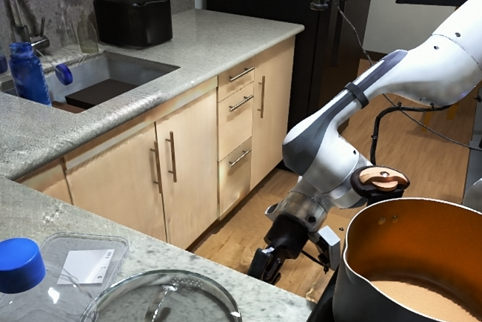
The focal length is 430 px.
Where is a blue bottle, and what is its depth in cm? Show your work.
Pixel: (24, 72)
Edges: (12, 80), (43, 71)
Span in the image = sqrt((43 - 12)^2 + (80 - 71)^2) = 32 px
Real span: about 9.6 cm
Distance = focal length * real span / span in the image = 430 * 9.6 / 32 = 129.0 cm
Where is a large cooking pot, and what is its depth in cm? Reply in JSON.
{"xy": [459, 273], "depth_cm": 62.3}
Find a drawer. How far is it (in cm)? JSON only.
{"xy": [231, 195], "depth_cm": 212.0}
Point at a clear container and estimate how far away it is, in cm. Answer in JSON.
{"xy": [59, 320], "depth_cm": 34.7}
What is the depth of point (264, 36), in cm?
196.2
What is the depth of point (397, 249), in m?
0.643
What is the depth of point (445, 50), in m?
0.667
